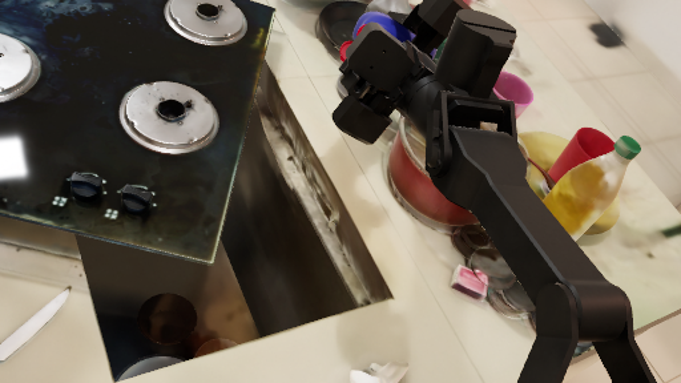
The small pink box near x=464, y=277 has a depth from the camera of 0.91 metres.
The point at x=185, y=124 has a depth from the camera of 0.85 metres.
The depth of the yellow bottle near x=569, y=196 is 0.87 metres.
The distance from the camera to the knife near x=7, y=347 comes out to 0.67 metres.
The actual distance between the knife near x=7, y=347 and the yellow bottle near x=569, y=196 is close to 0.74 metres.
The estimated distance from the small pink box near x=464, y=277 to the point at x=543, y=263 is 0.50 metres.
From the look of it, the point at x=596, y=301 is 0.39 metres from the camera.
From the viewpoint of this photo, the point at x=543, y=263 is 0.42 metres away.
